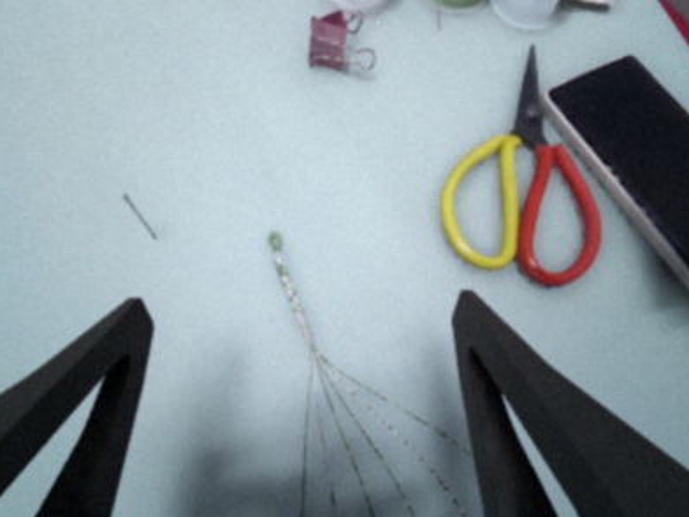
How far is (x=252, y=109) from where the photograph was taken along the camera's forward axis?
0.24m

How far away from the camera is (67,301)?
0.20 m

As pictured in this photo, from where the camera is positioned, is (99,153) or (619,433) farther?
(99,153)

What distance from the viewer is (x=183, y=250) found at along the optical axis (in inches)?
8.31

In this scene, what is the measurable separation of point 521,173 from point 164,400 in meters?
0.23

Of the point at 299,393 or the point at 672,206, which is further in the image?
the point at 672,206

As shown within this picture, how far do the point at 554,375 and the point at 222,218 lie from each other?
7.12 inches

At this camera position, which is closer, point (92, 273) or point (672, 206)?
point (92, 273)

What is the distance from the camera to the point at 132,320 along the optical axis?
107mm

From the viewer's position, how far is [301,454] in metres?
0.19

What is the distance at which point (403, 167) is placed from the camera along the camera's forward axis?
23.8cm

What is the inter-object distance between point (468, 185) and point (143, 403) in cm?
20.6

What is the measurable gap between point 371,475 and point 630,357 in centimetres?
14.6

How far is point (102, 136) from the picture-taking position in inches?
8.93

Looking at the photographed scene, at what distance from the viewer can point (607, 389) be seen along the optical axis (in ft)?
0.69

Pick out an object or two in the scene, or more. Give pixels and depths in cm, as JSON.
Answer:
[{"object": "black phone", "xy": [686, 192], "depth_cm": 23.6}, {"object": "pink binder clip", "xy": [331, 55], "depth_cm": 24.4}]

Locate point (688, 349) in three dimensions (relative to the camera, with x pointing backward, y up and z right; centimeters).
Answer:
(-22.0, -4.7, 17.9)

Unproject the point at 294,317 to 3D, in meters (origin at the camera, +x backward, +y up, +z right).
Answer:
(-0.206, -0.030, -0.026)
